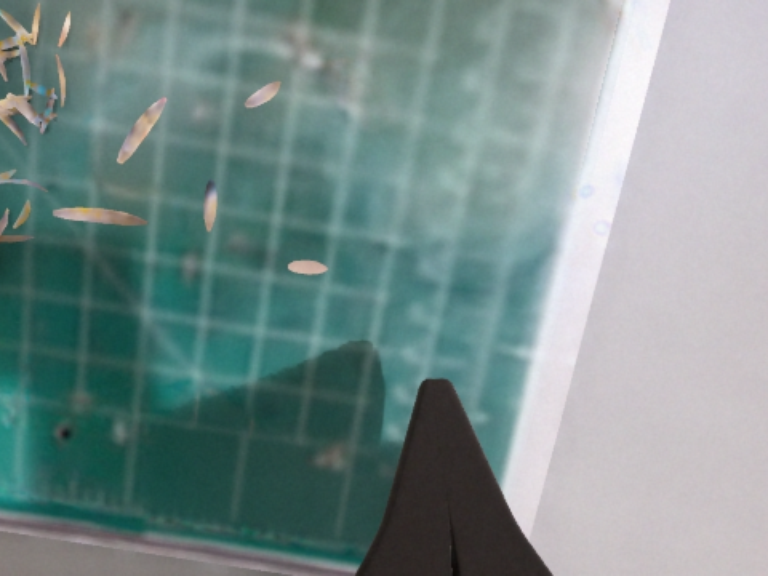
What is the fingertip distance to the spot at pixel x=532, y=20? Use centimetres.
Answer:
7.5 centimetres.
I want to know the distance between the gripper fingertips and the spot at pixel x=140, y=136. Use centimetres.
Answer:
7.8 centimetres.
What forward distance along the approach axis separates the fingertips from the spot at pixel x=255, y=168? Use centimetres.
Answer:
4.3 centimetres.
Looking at the image, how far left or right of the fingertips is the spot at pixel x=255, y=168? Use centimetres.
Answer:
Left: 3.6 centimetres.
